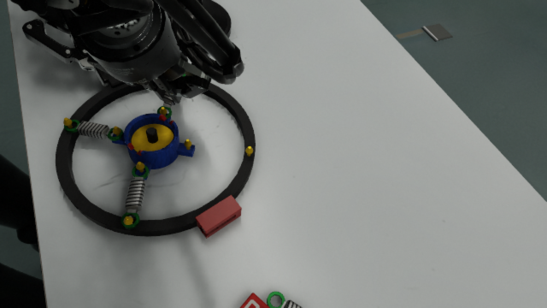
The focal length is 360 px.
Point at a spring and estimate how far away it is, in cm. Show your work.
Position in the image: (135, 198)
Edges: (128, 229), (140, 175)
Size in pixels = sqrt((140 - 128)**2 + (229 - 175)**2) = 55 px
Real size ~ 6.0 cm
Distance from the camera = focal length * real size / size in pixels = 360 * 6.0 / 55 = 39.3 cm
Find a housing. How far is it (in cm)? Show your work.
Position in the image: (151, 118)
Edges: (134, 118), (169, 165)
Size in pixels = sqrt((169 - 134)**2 + (165 - 118)**2) = 59 px
Real size ~ 6.8 cm
Distance from the camera = focal length * real size / size in pixels = 360 * 6.8 / 59 = 41.5 cm
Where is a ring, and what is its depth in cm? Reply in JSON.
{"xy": [210, 212], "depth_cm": 38.1}
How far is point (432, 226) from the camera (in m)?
0.425
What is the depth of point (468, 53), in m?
1.846
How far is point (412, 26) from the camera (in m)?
1.926
